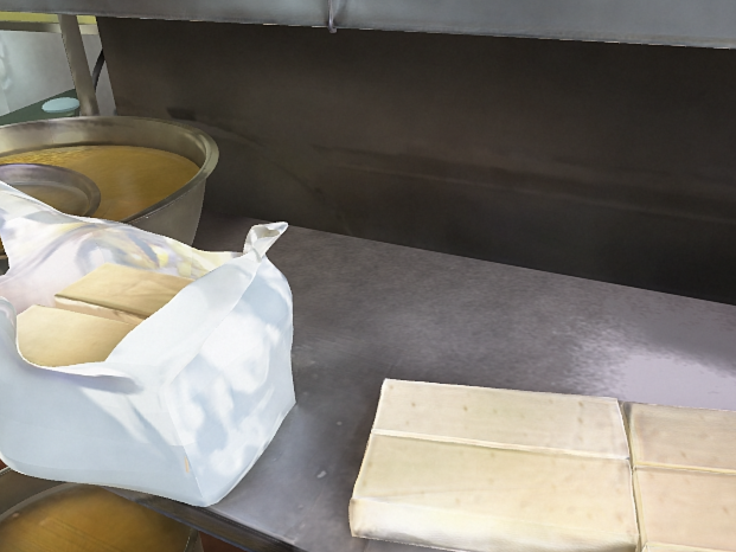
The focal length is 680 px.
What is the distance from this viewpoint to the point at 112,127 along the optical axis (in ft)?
3.664

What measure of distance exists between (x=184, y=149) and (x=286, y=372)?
1.681 ft

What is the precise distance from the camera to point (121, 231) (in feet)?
2.405

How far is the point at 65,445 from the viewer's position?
60.2 centimetres

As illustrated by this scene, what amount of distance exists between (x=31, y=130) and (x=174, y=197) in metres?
0.452

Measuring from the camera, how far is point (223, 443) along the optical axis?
1.964ft

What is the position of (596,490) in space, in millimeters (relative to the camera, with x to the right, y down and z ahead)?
(181, 170, 543)

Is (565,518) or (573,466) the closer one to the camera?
(565,518)

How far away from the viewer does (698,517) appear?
0.519 m

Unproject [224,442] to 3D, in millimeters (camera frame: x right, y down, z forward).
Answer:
(-126, 146, 600)

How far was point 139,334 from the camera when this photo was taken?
1.728ft

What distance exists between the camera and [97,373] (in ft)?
1.807

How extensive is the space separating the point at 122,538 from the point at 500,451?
0.783 meters

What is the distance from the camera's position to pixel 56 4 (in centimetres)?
40.7

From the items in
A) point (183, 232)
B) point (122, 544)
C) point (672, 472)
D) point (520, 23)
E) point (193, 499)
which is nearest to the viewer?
point (520, 23)

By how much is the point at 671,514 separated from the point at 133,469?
17.39 inches

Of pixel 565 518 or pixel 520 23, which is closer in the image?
pixel 520 23
